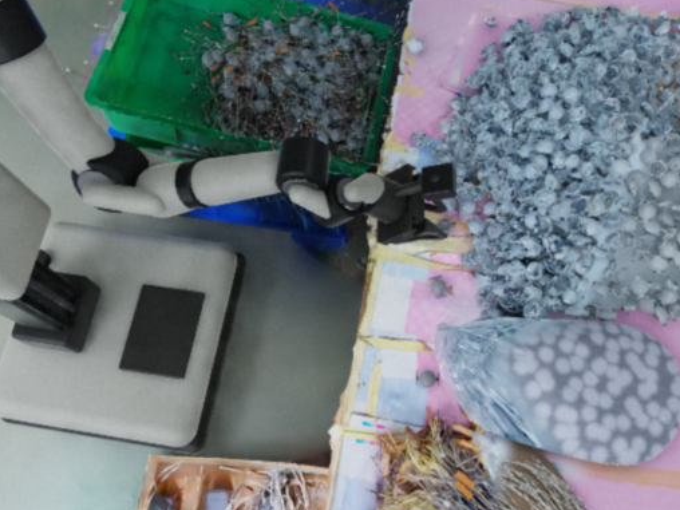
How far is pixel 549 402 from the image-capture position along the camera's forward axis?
2.807 feet

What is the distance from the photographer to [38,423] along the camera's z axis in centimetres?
151.2

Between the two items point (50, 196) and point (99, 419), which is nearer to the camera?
point (99, 419)

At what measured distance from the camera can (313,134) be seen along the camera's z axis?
1347 mm

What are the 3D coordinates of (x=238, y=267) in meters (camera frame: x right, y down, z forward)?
(-0.247, 0.030, 1.662)

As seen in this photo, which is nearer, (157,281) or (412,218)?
(412,218)

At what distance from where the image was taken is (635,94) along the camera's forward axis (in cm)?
103.5

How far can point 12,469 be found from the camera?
1.641 meters

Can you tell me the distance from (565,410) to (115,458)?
117.0 cm

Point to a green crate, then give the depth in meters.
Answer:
(180, 47), 1.478 meters

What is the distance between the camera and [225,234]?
181.9cm

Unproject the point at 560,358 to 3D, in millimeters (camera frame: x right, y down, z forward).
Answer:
(285, 133, 865)

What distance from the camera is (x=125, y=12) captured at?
135.7 centimetres

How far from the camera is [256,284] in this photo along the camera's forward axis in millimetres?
1762

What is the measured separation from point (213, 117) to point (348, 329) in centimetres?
62.2

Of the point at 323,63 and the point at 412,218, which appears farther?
the point at 323,63

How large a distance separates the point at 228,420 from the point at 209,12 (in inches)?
37.11

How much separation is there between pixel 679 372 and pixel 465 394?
291mm

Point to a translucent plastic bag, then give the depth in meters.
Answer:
[516, 383], 0.866 meters
